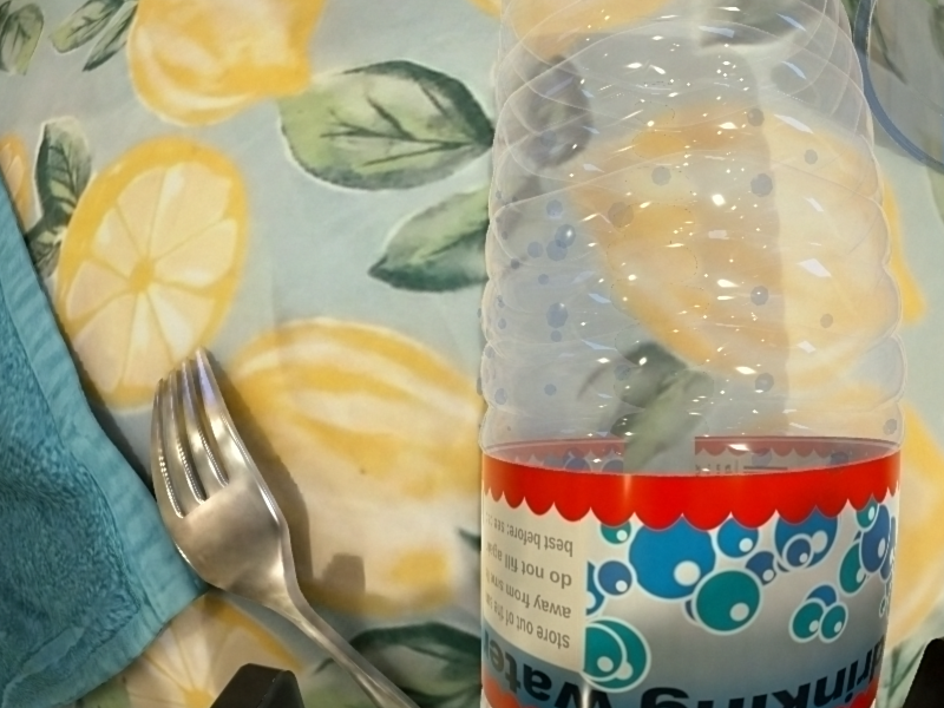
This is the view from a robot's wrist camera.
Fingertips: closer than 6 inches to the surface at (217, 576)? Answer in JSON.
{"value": true}
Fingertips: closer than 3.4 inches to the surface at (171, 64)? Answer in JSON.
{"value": false}
